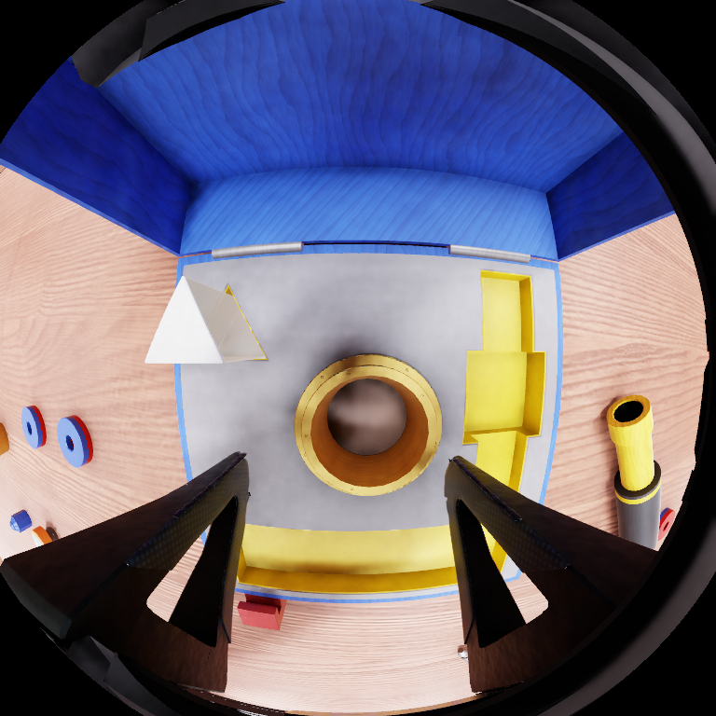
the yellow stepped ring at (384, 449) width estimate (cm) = 5
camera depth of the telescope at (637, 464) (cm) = 11
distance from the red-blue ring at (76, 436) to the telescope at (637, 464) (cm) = 37
